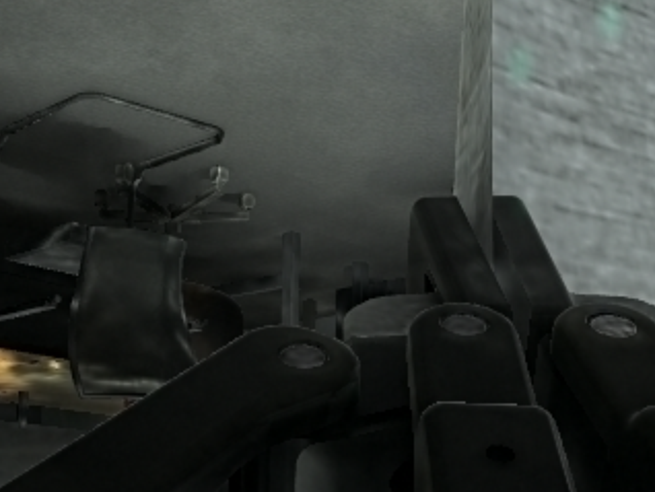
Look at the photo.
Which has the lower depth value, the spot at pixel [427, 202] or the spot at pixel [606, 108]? The spot at pixel [427, 202].
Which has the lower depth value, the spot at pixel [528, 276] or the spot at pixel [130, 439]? The spot at pixel [130, 439].
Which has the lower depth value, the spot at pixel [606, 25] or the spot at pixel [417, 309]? The spot at pixel [417, 309].
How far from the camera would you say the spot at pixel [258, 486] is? About 5.0 inches from the camera.
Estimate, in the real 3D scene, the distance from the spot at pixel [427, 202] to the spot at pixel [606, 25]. My estimate is 3.0 inches.
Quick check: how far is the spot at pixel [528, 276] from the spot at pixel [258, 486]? Straight line: 1.7 inches.
